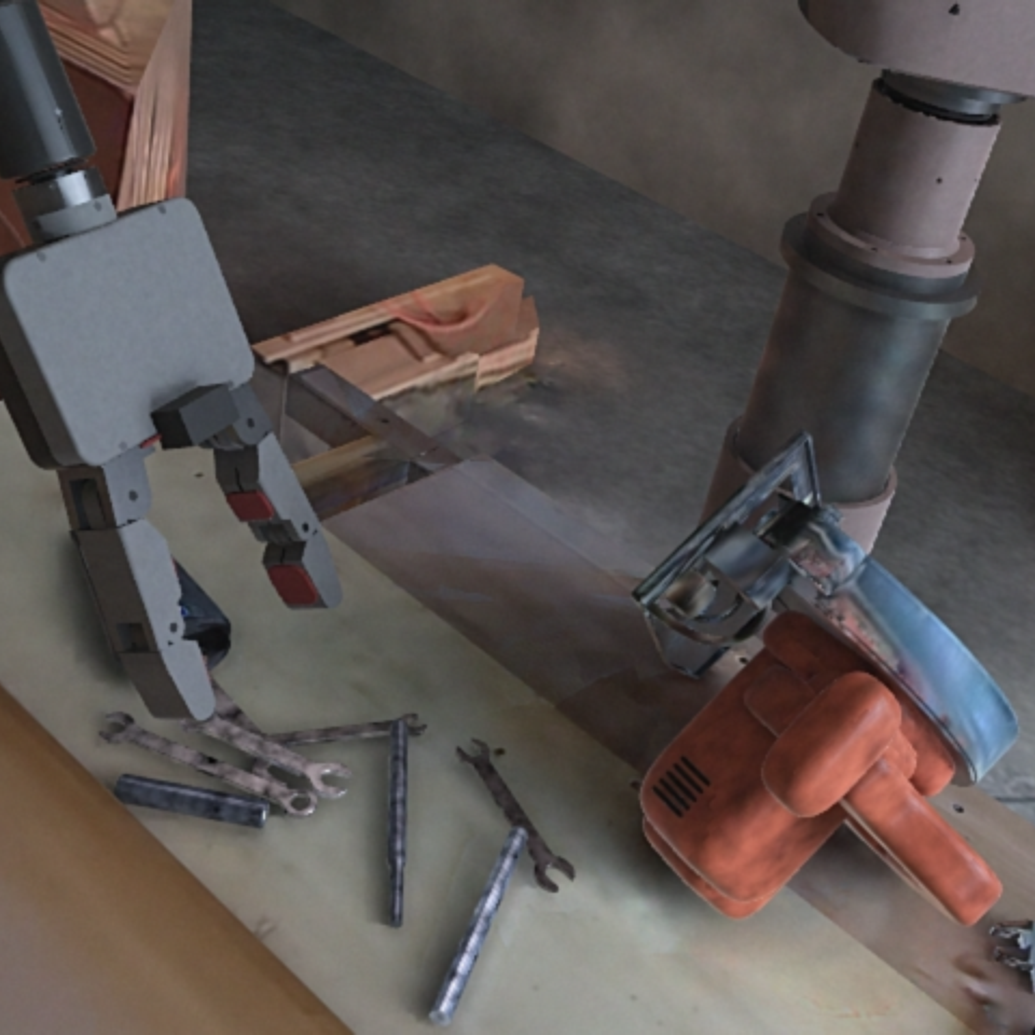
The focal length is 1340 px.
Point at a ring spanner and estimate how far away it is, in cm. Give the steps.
Location: (201, 762)
Opposite edges: (123, 731), (315, 808)
Size in the image = sqrt((315 - 123)^2 + (808 - 731)^2) = 207 px
Real size ≈ 13.5 cm
Distance = focal length * real size / size in the image = 1340 * 13.5 / 207 = 87.4 cm
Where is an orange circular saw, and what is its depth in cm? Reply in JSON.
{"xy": [824, 736], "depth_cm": 69.2}
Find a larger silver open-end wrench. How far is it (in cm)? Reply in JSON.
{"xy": [218, 729], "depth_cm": 85.5}
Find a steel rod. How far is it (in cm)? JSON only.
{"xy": [501, 867], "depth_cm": 81.1}
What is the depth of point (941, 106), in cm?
96.4
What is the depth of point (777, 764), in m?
0.70
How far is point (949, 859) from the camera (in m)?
0.74
